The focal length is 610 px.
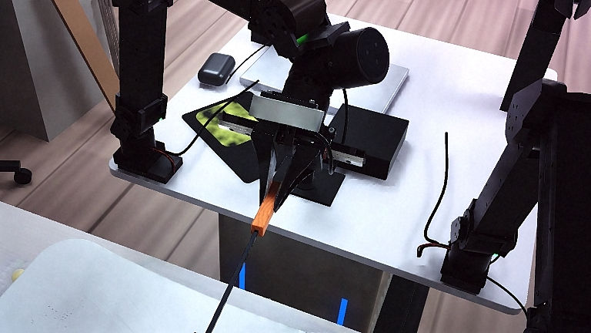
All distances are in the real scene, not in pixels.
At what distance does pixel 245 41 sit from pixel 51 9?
3.166ft

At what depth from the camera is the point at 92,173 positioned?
217.8 centimetres

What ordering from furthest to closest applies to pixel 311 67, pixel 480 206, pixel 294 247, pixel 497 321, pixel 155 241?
pixel 155 241
pixel 497 321
pixel 294 247
pixel 480 206
pixel 311 67

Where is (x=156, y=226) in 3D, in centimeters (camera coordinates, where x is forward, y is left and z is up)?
(200.9, 46.1, -19.8)

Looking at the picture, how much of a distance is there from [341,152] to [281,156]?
0.479m

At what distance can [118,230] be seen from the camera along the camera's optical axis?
1985 mm

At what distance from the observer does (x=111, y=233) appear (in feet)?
6.467

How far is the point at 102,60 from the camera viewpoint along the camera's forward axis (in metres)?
2.204

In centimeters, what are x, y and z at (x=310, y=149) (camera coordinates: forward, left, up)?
(65.4, -1.6, 1.8)

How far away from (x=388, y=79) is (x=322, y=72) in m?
0.698

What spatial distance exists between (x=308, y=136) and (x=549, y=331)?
314 millimetres

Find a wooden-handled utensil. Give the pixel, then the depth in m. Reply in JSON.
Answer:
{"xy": [265, 214], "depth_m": 0.644}

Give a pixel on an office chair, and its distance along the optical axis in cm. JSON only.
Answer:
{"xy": [24, 174], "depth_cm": 208.2}

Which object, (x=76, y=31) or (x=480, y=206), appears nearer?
(x=480, y=206)

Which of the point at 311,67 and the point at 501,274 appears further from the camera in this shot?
the point at 501,274

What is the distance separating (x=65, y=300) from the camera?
0.822 m

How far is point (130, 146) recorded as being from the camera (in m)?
1.048

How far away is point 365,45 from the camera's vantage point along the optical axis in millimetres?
648

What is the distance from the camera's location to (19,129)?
7.609 ft

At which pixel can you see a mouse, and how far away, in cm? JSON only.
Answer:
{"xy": [215, 74], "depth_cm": 128.7}
